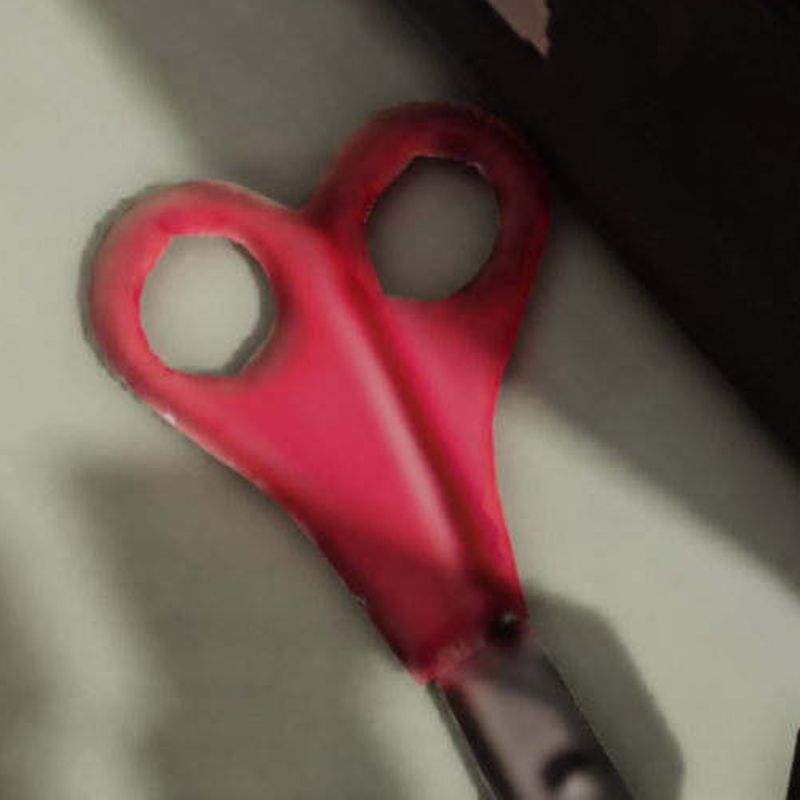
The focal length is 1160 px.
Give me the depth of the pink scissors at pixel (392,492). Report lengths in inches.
5.1 in.
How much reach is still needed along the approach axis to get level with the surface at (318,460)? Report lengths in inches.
1.2 in forward.
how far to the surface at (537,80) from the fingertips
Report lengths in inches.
My estimate: 3.1 in.
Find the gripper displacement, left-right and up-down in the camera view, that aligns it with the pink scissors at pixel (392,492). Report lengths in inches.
0.2 in right and 0.6 in up, then it's aligned.
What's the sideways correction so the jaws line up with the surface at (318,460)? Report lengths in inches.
It comes to 0.1 in left.
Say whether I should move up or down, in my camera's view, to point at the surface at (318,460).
Nudge it up.
